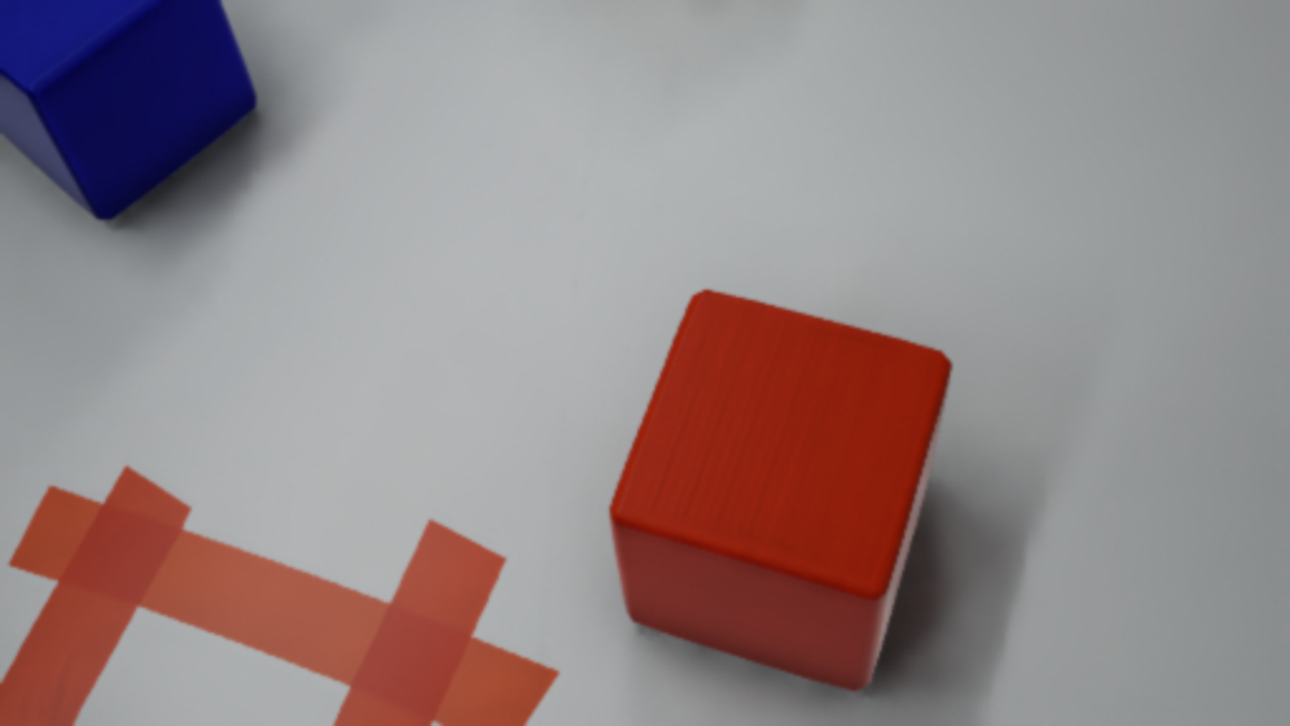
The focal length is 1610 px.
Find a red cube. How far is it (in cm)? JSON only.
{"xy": [724, 492], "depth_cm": 27.5}
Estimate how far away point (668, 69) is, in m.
0.386
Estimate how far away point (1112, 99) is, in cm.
37.6
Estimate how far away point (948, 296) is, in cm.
35.1
